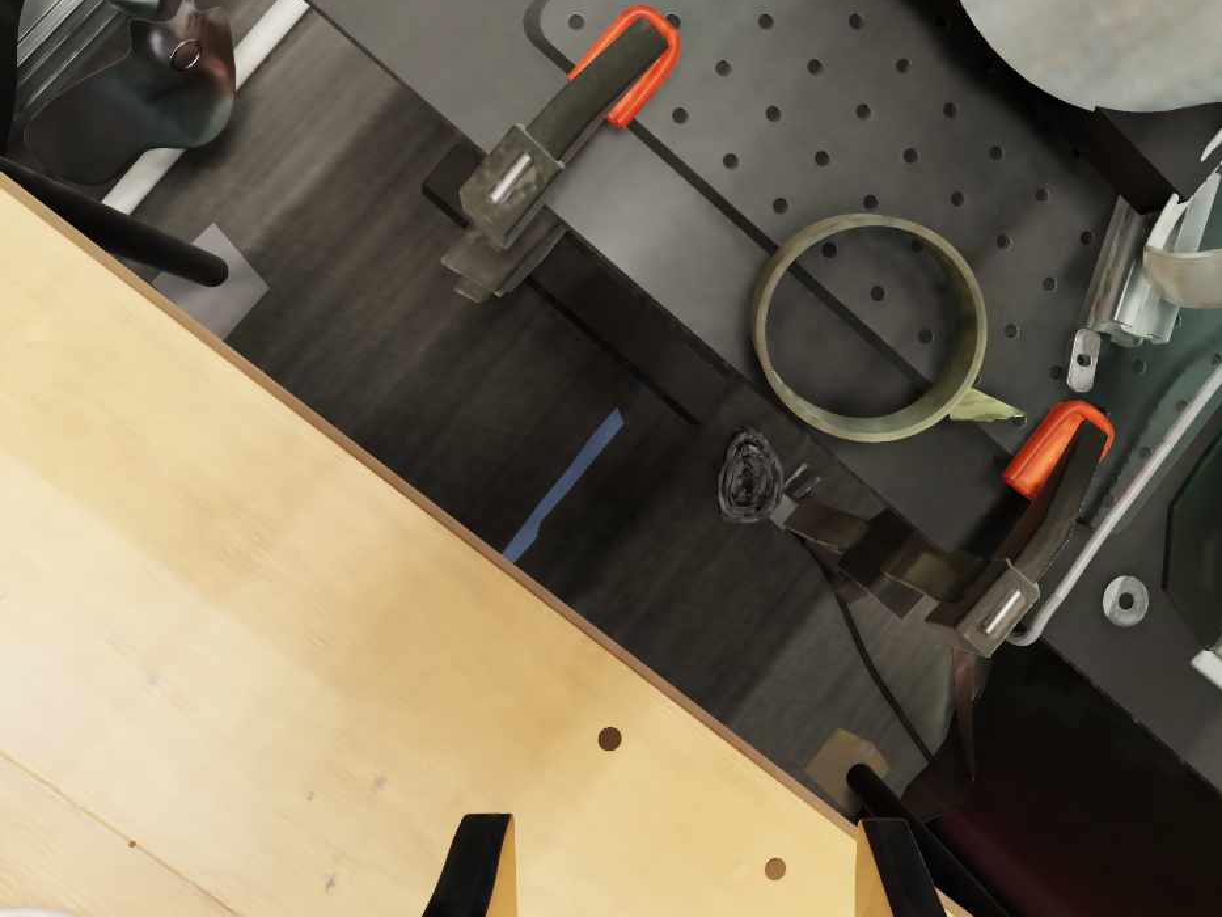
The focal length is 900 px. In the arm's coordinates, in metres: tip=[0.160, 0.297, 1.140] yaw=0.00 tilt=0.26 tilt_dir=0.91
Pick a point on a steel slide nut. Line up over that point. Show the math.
Steel slide nut: at (1083, 381)
Where the gripper would land: (540, 449)
Gap right in the image ≈ 0.198 m
Gap up in the image ≈ 0.075 m
Image right, in the arm's axes = (cos(yaw), sin(yaw)) = (cos(0.00), sin(0.00)) = (1.000, 0.000)
Image up, in the arm's axes = (-sin(yaw), cos(yaw)) = (0.000, 1.000)
Move = gap right · image right + gap up · image up = 0.198 · (1.000, 0.000) + 0.075 · (0.000, 1.000) = (0.198, 0.075) m
Target = tip + move = (0.160, 0.297) + (0.198, 0.075) = (0.358, 0.372) m
Length of the move = √(0.198² + 0.075²) = 0.212 m
Lined up already (within 0.02 m)? 0.212 ≥ 0.02, so no
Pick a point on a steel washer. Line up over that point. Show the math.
Steel washer: at (1107, 601)
Where the gripper would land: (540, 449)
Gap right in the image ≈ 0.218 m
Gap up in the image ≈ -0.016 m
Image right, in the arm's axes = (cos(yaw), sin(yaw)) = (cos(0.00), sin(0.00)) = (1.000, 0.000)
Image up, in the arm's axes = (-sin(yaw), cos(yaw)) = (0.000, 1.000)
Move = gap right · image right + gap up · image up = 0.218 · (1.000, 0.000) + (-0.016) · (0.000, 1.000) = (0.218, -0.016) m
Target = tip + move = (0.160, 0.297) + (0.218, -0.016) = (0.378, 0.281) m
Length of the move = √(0.218² + (-0.016)²) = 0.219 m
Lined up already (within 0.02 m)? 0.219 ≥ 0.02, so no
